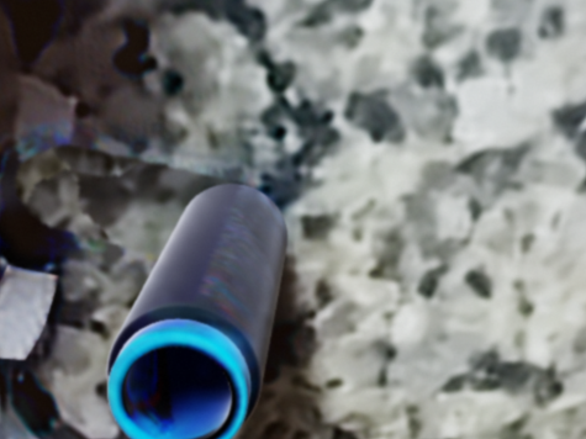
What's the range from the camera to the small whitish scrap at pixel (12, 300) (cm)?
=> 16.5
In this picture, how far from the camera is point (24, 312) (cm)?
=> 16.5
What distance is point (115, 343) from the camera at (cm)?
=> 10.9
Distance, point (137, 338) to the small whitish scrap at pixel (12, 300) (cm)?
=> 6.6
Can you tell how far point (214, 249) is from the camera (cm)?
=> 12.6
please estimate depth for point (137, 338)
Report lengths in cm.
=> 10.5
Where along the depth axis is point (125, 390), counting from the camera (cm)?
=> 10.7
